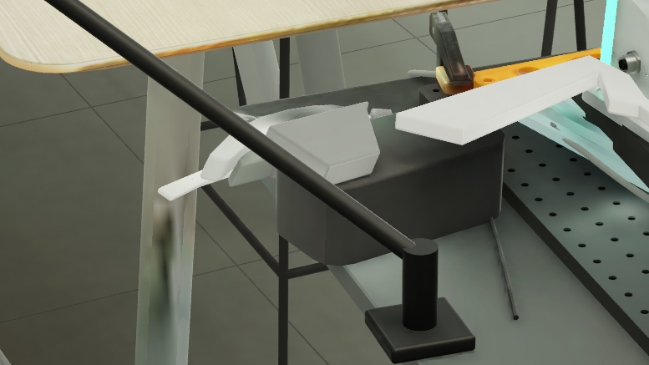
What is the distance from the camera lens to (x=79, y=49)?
6.910 ft

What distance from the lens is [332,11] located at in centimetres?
216.6

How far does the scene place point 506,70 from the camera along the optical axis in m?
2.107

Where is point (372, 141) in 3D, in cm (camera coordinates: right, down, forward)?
(3.5, -2.9, 189.2)

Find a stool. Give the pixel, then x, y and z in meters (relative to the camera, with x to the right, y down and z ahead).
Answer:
[280, 270], at (-0.057, 0.112, 3.385)

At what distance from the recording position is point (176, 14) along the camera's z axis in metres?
2.165

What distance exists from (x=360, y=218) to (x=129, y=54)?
0.624 feet

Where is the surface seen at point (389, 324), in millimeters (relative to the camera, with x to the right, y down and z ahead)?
(44, 96, 1785)

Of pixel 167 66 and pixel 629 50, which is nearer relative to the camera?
pixel 167 66

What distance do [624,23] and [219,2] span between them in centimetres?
38.2

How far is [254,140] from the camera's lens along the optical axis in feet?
5.790

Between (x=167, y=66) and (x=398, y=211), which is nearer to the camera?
(x=167, y=66)

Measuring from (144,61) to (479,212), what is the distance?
0.303m

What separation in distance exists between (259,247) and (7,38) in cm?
134.7

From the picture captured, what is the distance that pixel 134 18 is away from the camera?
84.98 inches

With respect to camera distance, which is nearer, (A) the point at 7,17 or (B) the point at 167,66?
(B) the point at 167,66

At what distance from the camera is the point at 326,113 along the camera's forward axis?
1.935 m

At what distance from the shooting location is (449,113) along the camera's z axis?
1.885m
